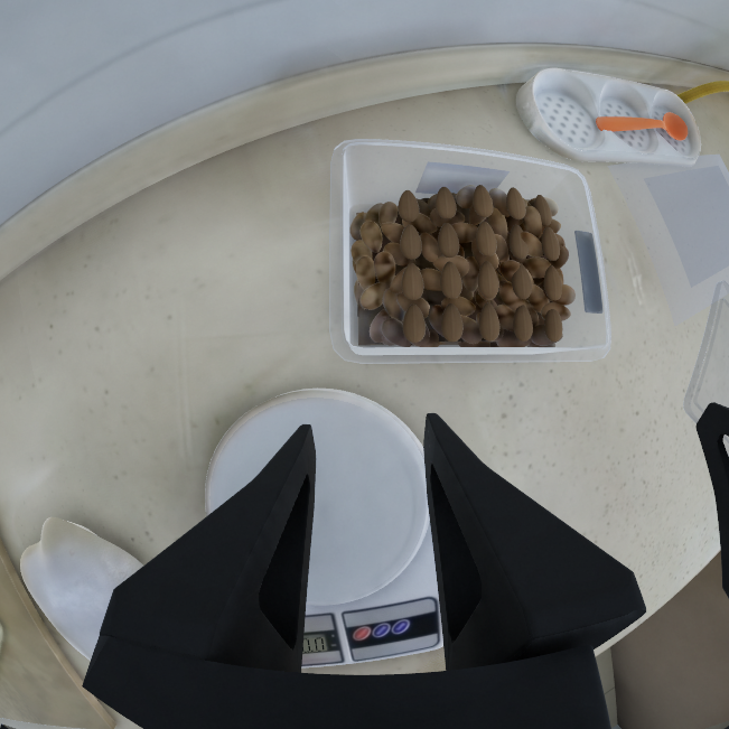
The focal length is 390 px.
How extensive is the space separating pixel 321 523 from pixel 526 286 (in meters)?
0.193

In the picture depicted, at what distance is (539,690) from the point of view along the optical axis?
3.2 centimetres

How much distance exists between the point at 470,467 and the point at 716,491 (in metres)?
0.132

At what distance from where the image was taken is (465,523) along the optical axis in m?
0.068

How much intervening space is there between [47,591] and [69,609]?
0.91 inches

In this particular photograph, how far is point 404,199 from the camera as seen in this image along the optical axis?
238 millimetres

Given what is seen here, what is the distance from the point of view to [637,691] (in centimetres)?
86.6

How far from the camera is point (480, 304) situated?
9.32 inches

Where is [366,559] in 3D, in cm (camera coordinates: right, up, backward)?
(0.1, -12.1, -22.3)

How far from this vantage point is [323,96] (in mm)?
259

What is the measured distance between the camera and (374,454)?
22.8cm

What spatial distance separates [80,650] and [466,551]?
32.8 cm

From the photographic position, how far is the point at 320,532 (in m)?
0.222

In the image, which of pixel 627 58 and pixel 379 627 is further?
pixel 627 58

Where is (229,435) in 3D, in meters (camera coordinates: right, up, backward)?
(-0.081, -0.042, -0.222)

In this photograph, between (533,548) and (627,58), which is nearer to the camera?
(533,548)

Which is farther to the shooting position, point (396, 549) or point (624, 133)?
point (624, 133)
